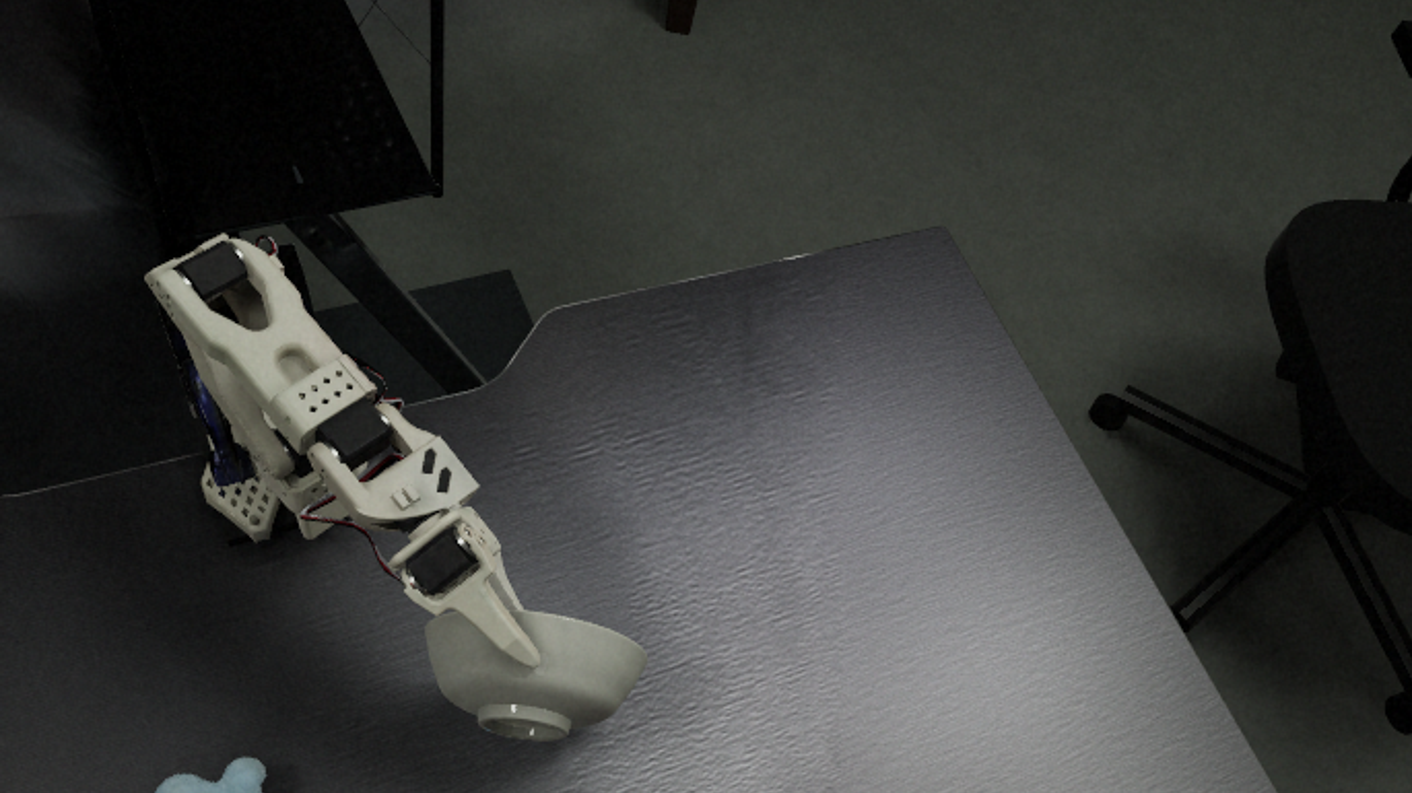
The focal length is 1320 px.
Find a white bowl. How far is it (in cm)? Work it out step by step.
Position in the image: (600, 674)
Opposite edges: (430, 664), (634, 687)
Apparent size = sqrt((634 - 430)^2 + (687 - 664)^2) = 205 px
Real size ≈ 12.2 cm
Distance from the camera = focal length * real size / apparent size = 1320 * 12.2 / 205 = 78.6 cm
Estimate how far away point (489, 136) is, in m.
2.092
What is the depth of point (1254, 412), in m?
2.119
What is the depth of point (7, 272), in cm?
131.4
